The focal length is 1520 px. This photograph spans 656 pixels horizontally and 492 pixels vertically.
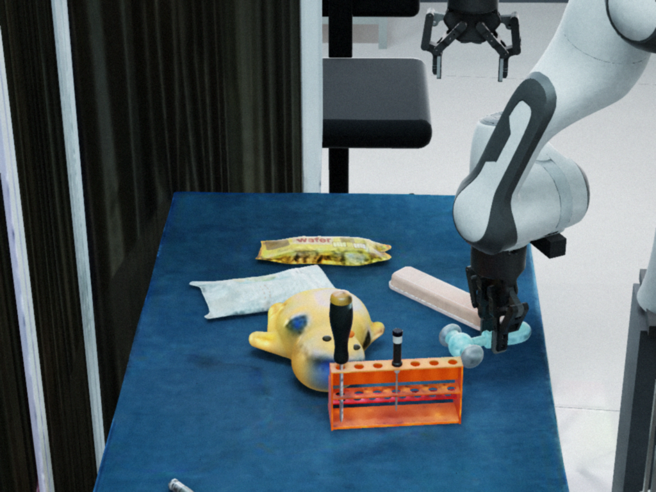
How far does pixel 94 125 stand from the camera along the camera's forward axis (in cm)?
251.0

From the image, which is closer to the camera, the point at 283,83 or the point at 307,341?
the point at 307,341

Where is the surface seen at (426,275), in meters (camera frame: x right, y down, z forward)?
(0.151, 0.045, 2.329)

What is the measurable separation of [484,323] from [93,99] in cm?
78.9

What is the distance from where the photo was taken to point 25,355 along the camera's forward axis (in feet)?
6.730

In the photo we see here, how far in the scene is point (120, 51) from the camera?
8.177 ft

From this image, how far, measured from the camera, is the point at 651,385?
2.277 metres

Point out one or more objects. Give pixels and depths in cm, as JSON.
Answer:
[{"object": "pink long box", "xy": [454, 297], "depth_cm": 226.9}, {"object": "orange rack", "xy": [432, 414], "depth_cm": 203.6}, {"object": "black screwdriver", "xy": [339, 306], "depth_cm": 192.1}, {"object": "light blue toy hammer", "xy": [451, 338], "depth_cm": 209.4}, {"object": "yellow snack bag", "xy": [312, 250], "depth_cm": 239.0}]

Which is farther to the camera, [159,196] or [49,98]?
[159,196]

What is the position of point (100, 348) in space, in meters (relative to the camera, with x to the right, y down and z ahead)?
(-0.403, 0.181, 2.693)

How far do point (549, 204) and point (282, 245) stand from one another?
2.145 ft

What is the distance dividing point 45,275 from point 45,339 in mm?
95

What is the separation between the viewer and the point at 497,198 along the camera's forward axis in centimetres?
182.8

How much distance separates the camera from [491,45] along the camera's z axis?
224.5 cm

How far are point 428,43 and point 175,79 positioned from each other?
0.525 metres

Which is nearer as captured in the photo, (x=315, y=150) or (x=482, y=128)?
(x=482, y=128)

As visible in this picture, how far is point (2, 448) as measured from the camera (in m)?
1.933

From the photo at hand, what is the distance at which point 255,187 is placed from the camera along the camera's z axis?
2812mm
